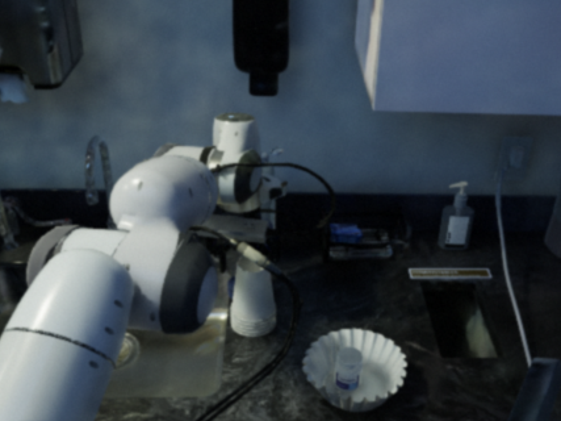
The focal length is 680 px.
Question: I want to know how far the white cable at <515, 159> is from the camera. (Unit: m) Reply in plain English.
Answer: Approximately 1.52 m.

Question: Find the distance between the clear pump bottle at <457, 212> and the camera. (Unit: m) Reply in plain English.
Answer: I'd estimate 1.50 m.

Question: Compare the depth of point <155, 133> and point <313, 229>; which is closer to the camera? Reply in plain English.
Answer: The closer one is point <313, 229>.

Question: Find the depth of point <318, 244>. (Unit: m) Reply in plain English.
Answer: 1.57 m.

